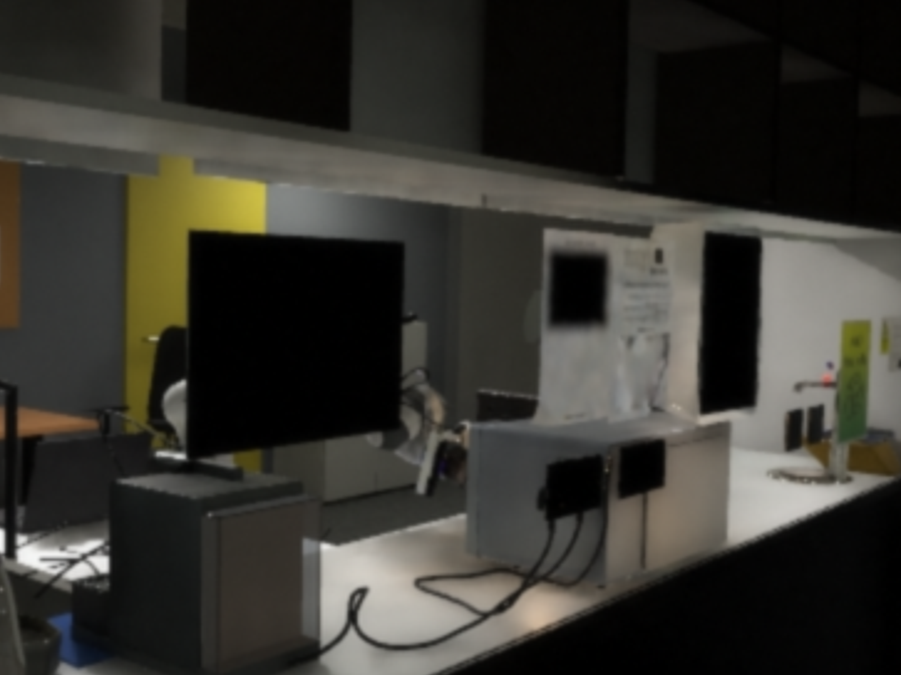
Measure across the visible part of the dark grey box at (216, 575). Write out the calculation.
Physical span ~ 28.7 cm
Edges: (109, 546), (320, 604)
Span in pixels = sqrt((320 - 109)**2 + (604 - 546)**2) = 219 px
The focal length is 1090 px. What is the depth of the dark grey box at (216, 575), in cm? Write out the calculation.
Depth = focal length * physical span / span in pixels = 1090 * 28.7 / 219 = 142.8 cm
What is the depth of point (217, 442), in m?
1.108
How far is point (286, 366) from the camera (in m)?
1.178
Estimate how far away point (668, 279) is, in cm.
185.9
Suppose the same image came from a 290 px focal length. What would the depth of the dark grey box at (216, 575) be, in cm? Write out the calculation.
Depth = focal length * physical span / span in pixels = 290 * 28.7 / 219 = 38.0 cm
